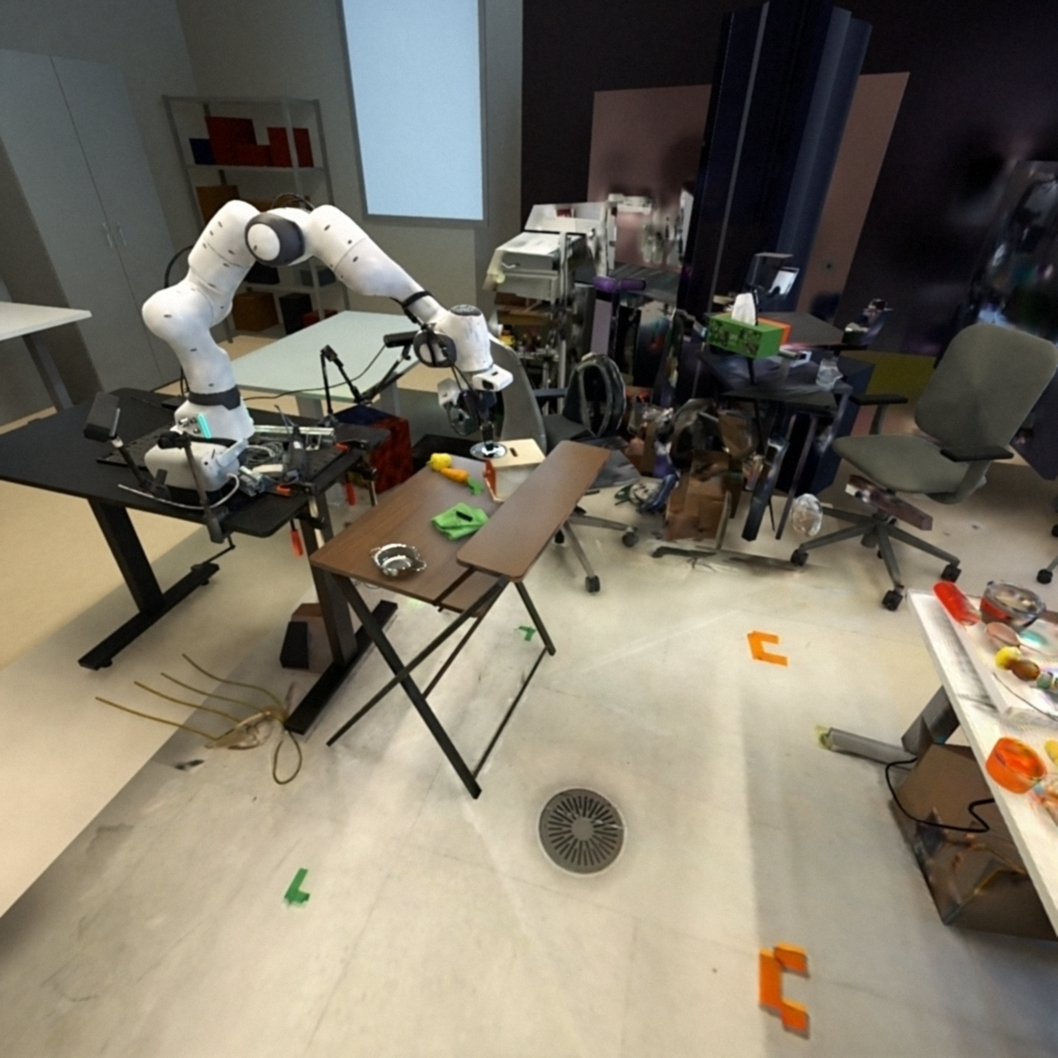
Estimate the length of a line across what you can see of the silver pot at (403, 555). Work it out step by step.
Physical size ≈ 9.4 cm
Opposite edges: (377, 565), (418, 556)
Size in pixels = √((418 - 377)² + (565 - 556)²) = 42 px
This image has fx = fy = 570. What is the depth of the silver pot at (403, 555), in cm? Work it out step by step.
Depth = focal length · physical size / size in pixels = 570 · 9.4 / 42 = 127.6 cm
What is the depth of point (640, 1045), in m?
1.172
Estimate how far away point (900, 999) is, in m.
1.244
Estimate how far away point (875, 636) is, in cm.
217.9
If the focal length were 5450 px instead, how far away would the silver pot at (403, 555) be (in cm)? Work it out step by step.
Depth = focal length · physical size / size in pixels = 5450 · 9.4 / 42 = 1219.8 cm
